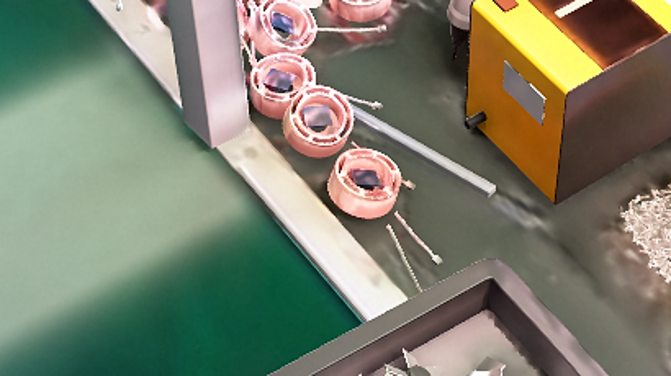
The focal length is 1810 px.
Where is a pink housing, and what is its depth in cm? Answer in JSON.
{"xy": [344, 190], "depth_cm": 144.3}
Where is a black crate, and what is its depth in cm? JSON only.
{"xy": [364, 342], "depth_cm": 120.7}
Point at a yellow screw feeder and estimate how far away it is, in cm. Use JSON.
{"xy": [549, 90], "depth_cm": 138.9}
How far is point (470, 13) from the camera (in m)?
1.441
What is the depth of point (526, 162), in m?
1.476
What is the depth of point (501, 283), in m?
1.240
